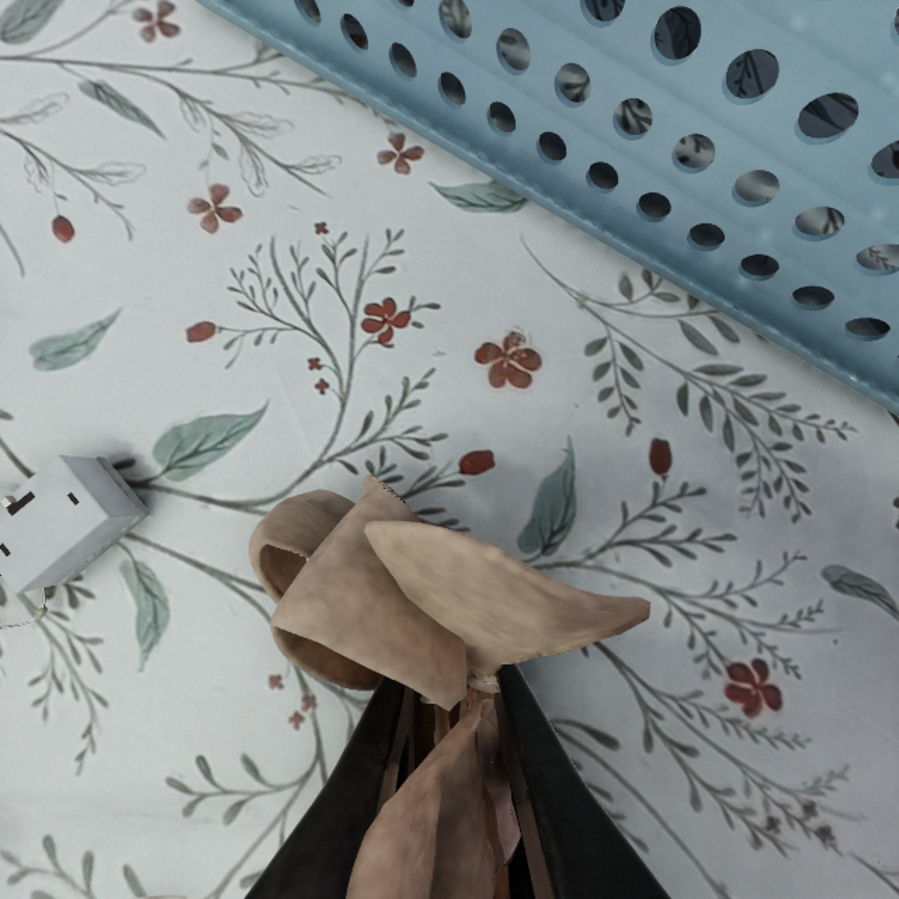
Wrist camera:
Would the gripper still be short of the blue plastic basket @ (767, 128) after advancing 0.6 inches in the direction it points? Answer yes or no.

Yes.

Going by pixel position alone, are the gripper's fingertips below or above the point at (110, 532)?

Below.

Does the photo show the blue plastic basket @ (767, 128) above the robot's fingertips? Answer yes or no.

Yes.

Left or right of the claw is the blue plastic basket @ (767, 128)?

Right.

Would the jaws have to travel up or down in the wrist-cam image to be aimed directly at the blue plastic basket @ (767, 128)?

Up.

